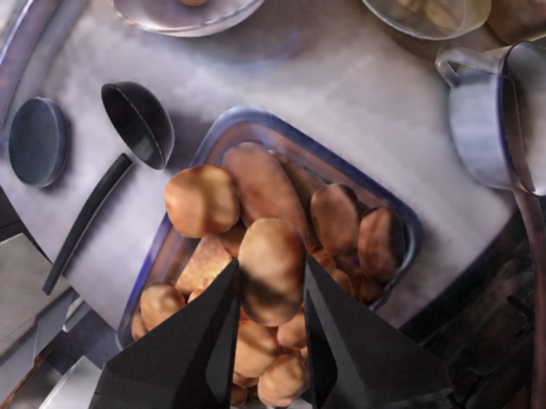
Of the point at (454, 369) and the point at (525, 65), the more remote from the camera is the point at (454, 369).
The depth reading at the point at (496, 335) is 218 mm.
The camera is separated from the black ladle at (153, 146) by 193 mm.
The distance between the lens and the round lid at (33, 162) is 184 mm.
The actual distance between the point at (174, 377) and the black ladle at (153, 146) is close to 187 mm.
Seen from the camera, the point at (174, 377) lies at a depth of 42 mm.
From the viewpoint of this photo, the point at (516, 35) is 148 mm away.
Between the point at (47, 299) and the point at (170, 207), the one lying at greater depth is the point at (47, 299).
